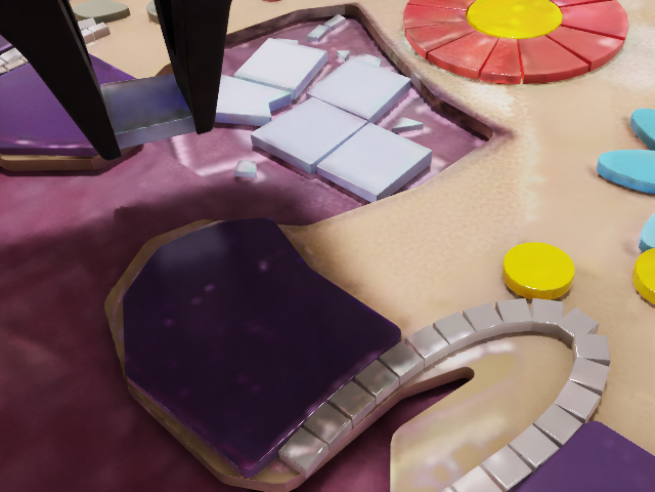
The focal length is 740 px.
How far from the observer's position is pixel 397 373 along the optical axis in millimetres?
123

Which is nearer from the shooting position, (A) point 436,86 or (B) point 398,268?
(B) point 398,268

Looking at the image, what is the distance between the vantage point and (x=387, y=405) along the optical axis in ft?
0.41

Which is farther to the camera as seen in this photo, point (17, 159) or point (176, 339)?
point (17, 159)

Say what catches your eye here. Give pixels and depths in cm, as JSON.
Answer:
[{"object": "white tile", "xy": [369, 86], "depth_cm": 18.8}]

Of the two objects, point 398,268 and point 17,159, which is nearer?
point 398,268

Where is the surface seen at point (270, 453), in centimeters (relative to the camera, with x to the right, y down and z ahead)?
(-0.9, 3.2, 11.4)

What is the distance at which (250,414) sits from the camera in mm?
119

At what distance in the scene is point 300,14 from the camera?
220 millimetres

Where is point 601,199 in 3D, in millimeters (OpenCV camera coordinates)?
(56, -10, 153)

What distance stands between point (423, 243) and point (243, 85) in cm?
7.3

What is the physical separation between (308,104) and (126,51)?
0.196 feet

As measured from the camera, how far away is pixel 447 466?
0.11 meters

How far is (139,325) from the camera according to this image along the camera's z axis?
13.4 cm

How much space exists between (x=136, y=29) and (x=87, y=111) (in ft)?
0.33

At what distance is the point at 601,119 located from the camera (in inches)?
6.77

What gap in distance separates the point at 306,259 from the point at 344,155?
0.03 meters

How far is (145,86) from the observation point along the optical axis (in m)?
0.15
